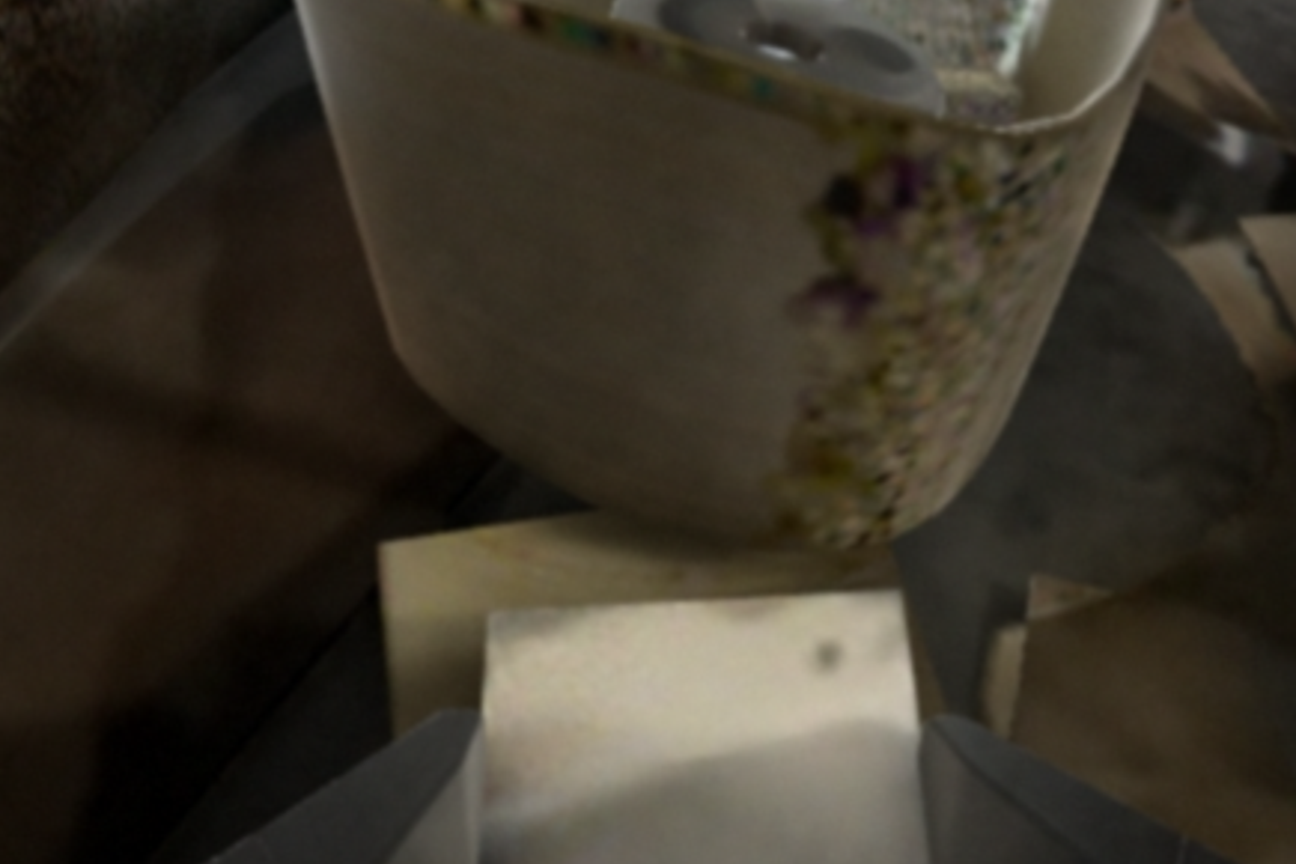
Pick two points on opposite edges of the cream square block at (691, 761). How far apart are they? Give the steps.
Real span: about 4.4 cm
Edges: (485, 761), (917, 761)
Span in the image = 917 - 485 = 432 px
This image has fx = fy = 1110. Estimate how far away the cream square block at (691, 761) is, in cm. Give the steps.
Depth = focal length * real span / span in the image = 1110 * 4.4 / 432 = 11.3 cm
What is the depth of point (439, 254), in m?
0.127
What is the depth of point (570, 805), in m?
0.106
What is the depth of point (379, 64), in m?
0.108
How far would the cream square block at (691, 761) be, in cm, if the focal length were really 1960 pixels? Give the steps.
Depth = focal length * real span / span in the image = 1960 * 4.4 / 432 = 20.0 cm
